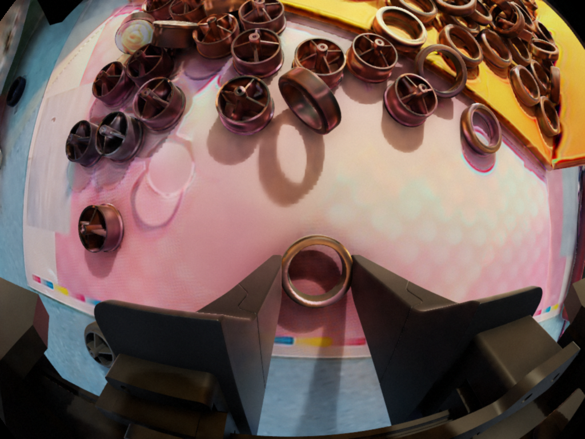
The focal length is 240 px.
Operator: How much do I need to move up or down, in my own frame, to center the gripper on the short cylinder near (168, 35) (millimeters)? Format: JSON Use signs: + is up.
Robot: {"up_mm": 118}
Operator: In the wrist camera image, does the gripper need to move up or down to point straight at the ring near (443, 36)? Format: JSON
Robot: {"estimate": "up"}
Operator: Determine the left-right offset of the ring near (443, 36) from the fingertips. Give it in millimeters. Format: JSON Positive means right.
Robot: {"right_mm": 85}
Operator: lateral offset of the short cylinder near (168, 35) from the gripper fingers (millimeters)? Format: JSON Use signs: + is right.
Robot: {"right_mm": -74}
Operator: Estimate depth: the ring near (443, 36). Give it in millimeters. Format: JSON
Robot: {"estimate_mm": 100}
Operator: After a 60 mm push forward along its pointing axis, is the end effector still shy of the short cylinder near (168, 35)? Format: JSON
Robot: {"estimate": false}
